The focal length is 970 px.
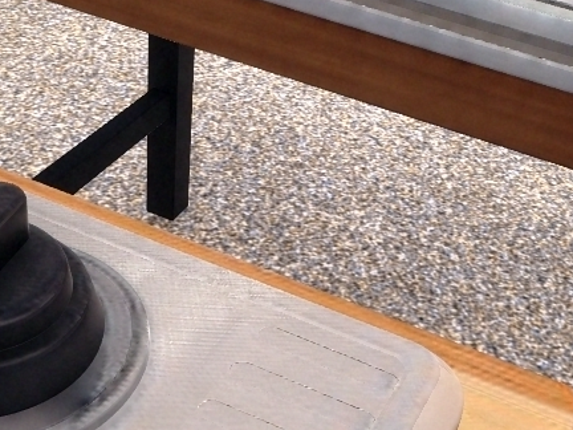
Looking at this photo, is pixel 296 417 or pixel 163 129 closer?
pixel 296 417

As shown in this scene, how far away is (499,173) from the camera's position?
1.229 metres

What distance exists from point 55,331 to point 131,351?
1.4 cm

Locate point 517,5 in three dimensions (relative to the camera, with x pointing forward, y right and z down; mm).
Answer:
(257, 61, -55)

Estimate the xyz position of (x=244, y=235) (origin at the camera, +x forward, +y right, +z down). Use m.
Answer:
(1.072, -0.046, 0.023)

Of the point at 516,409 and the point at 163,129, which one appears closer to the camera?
the point at 516,409

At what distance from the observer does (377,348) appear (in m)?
0.155

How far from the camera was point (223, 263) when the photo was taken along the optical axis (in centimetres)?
18.8

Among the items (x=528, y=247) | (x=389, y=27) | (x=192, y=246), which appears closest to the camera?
(x=192, y=246)

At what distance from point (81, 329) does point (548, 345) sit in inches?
35.09

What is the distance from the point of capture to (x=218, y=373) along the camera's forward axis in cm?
14.7

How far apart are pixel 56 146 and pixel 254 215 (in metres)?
0.263

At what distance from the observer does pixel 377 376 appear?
150mm

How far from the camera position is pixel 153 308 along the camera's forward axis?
0.517ft

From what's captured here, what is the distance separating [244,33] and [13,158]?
0.898 m

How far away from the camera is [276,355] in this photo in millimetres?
152

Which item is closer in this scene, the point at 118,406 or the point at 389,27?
the point at 118,406

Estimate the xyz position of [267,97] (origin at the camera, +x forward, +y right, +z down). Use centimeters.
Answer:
(132.6, -2.6, -15.9)

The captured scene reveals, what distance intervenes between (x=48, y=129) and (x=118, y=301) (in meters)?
1.092

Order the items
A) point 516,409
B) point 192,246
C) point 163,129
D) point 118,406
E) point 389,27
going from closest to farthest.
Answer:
point 118,406
point 516,409
point 192,246
point 389,27
point 163,129

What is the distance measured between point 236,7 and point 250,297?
15.9 cm

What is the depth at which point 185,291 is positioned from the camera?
0.162 m

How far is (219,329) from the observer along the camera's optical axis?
155 millimetres
